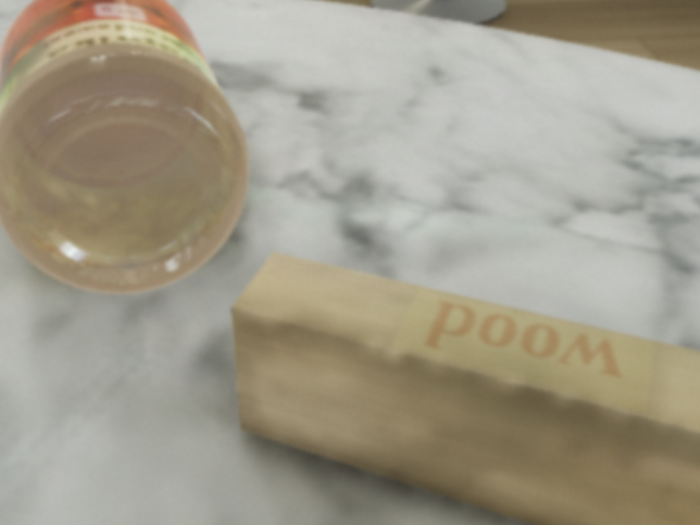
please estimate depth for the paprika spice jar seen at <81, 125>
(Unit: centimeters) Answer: 12.1 cm
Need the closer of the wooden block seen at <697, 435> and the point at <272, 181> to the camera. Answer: the wooden block seen at <697, 435>
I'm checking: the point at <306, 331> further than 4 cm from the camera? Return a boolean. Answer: true
